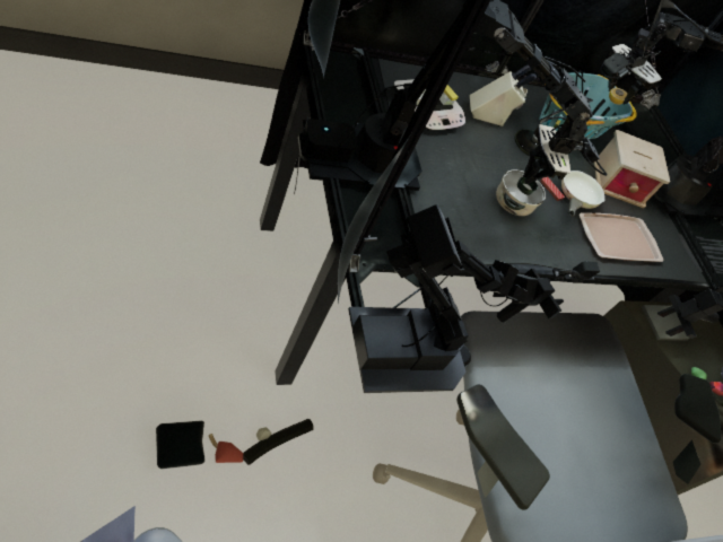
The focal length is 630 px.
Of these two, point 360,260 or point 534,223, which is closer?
point 360,260

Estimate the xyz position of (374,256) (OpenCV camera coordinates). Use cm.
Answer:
(2.8, -3.0, 135.7)

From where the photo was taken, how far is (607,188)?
1746mm

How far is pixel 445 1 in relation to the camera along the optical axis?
1.711 m

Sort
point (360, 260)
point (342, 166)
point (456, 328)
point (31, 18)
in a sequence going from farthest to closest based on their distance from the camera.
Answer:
1. point (31, 18)
2. point (342, 166)
3. point (360, 260)
4. point (456, 328)

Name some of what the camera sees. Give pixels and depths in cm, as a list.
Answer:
- pink toy tray [635,238]: 167.6 cm
- pan [575,188]: 172.4 cm
- wooden box [626,175]: 170.3 cm
- knife block [493,101]: 171.5 cm

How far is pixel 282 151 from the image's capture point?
6.543 feet

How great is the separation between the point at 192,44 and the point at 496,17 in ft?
5.542

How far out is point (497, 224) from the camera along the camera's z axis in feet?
5.058

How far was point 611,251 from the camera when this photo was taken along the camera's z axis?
5.297ft

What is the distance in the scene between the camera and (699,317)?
1366 millimetres

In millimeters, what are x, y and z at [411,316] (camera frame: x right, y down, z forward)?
(94, 86, 1186)

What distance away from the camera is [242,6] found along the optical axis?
95.88 inches

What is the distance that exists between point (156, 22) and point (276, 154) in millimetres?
830

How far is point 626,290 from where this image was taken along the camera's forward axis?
2.290 metres

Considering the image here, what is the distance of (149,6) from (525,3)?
4.651 feet

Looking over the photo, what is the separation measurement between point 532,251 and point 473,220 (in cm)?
16.0

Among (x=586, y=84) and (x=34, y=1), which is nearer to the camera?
(x=586, y=84)
